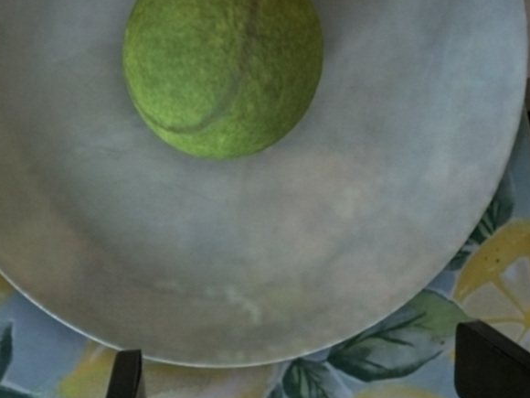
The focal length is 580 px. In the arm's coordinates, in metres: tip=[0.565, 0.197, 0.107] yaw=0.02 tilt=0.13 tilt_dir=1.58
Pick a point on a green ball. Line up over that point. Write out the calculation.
Green ball: pixel (227, 66)
Going straight down, the gripper lands at: (262, 307)
Gap right in the picture ≈ -0.013 m
Gap up in the picture ≈ 0.082 m
Picture right, in the arm's axes = (cos(yaw), sin(yaw)) = (cos(0.02), sin(0.02)) = (1.000, 0.020)
Picture up, in the arm's axes = (-sin(yaw), cos(yaw)) = (-0.020, 1.000)
Move = gap right · picture right + gap up · picture up = -0.013 · (1.000, 0.020) + 0.082 · (-0.020, 1.000) = (-0.015, 0.082) m
Target = tip + move = (0.565, 0.197) + (-0.015, 0.082) = (0.550, 0.279) m
Distance to move = √((-0.015)² + 0.082²) = 0.083 m
Lined up already (within 0.02 m)? 0.083 ≥ 0.02, so no
